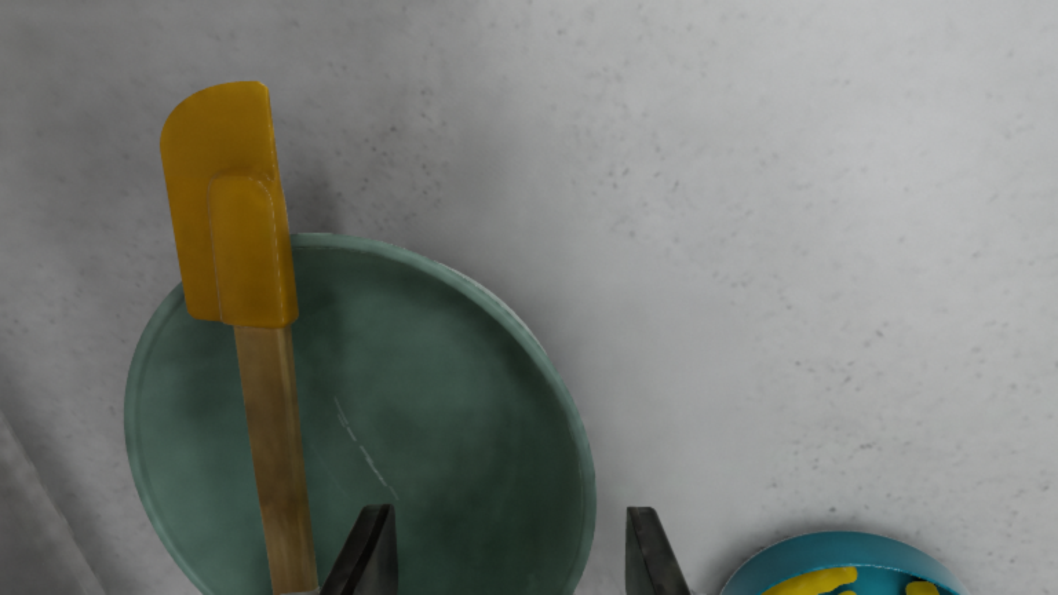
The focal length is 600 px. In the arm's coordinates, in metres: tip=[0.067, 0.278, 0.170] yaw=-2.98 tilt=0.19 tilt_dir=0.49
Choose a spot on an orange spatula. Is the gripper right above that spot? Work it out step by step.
Orange spatula: pixel (222, 161)
Where the gripper would land: (556, 389)
Offset right in the picture ≈ -0.090 m
Offset up in the picture ≈ 0.082 m
Picture right, in the arm's axes = (cos(yaw), sin(yaw)) = (cos(-2.98), sin(-2.98)) = (-0.987, -0.161)
Picture up, in the arm's axes = (-sin(yaw), cos(yaw)) = (0.161, -0.987)
Move = offset right × picture right + offset up × picture up = -0.090 × (-0.987, -0.161) + 0.082 × (0.161, -0.987) = (0.102, -0.066) m
Goal = tip + move = (0.067, 0.278) + (0.102, -0.066) = (0.169, 0.212) m
Length of the move = √(0.102² + (-0.066)²) = 0.121 m
Lined up (within 0.02 m)? 0.121 ≥ 0.02, so no
